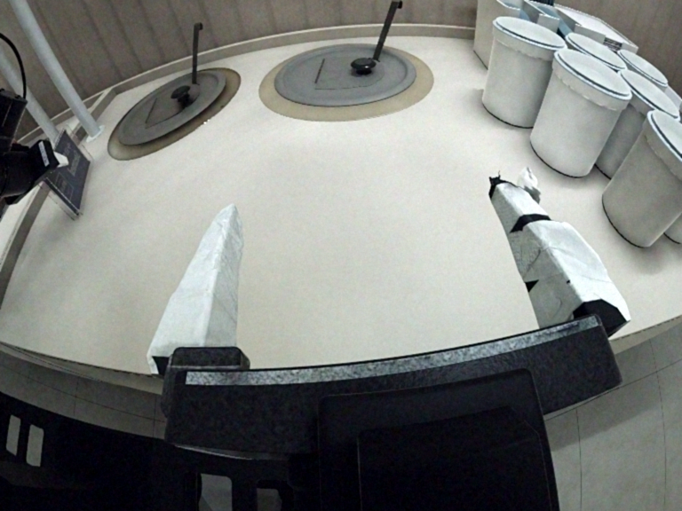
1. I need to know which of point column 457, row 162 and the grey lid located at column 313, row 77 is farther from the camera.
the grey lid located at column 313, row 77
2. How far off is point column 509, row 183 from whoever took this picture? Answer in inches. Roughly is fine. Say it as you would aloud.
four inches
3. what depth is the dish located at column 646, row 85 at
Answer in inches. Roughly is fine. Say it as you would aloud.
nine inches
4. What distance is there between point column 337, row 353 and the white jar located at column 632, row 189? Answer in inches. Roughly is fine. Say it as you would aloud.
fourteen inches
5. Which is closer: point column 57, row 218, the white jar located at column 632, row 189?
the white jar located at column 632, row 189
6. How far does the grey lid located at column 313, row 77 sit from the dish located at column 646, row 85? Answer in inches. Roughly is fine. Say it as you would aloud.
twenty-one inches
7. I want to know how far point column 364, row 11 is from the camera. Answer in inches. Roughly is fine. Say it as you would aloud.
twenty-one inches
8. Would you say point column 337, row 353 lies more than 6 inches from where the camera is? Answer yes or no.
yes
